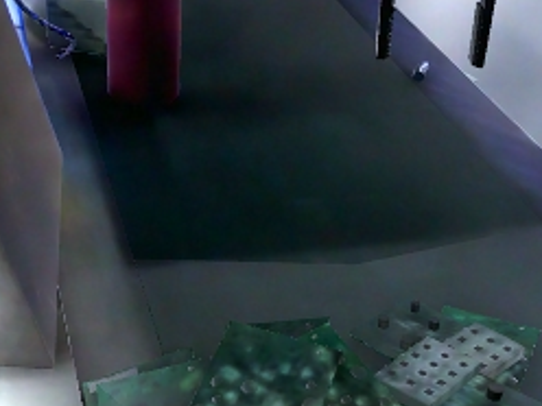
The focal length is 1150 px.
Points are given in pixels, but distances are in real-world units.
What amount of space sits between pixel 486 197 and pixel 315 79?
23.2 cm

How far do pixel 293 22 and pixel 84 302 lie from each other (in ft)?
1.71

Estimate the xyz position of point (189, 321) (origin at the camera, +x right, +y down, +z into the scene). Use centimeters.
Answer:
(-4.6, 6.7, 65.0)

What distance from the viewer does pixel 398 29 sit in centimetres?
111.4

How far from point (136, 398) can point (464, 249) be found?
0.935ft

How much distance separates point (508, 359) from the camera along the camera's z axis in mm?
603

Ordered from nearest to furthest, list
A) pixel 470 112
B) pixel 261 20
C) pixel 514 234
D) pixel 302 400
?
pixel 302 400 → pixel 514 234 → pixel 470 112 → pixel 261 20

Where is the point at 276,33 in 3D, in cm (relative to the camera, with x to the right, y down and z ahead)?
(0.5, -15.6, 108.3)

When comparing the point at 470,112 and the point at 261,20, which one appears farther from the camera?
the point at 261,20

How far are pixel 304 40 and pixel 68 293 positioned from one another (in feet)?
1.56

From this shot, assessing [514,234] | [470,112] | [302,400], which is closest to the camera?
[302,400]

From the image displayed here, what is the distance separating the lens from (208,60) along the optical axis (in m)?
1.01

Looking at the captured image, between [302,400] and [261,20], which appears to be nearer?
[302,400]

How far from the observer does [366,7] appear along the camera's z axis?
1165 mm

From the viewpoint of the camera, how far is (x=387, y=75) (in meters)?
1.01

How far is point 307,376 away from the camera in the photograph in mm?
525

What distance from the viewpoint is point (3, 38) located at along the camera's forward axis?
696mm

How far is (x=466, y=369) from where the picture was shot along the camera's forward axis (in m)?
0.57

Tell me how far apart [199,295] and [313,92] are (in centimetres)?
33.2

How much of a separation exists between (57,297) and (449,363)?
0.719 feet

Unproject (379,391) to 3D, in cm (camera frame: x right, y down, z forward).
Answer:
(5.0, 8.8, 53.1)

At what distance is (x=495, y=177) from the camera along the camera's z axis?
842 mm

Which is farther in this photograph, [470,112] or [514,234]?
[470,112]
